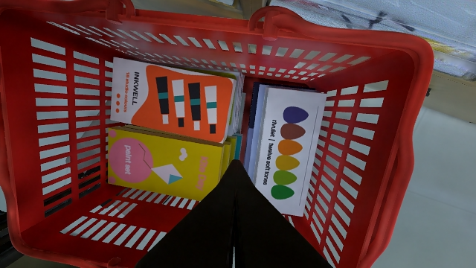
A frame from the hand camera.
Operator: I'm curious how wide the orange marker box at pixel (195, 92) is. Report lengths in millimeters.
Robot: about 110 millimeters
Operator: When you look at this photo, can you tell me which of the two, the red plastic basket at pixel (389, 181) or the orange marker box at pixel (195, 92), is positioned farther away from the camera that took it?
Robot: the orange marker box
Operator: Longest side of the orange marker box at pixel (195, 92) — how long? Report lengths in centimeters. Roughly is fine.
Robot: about 22 centimeters
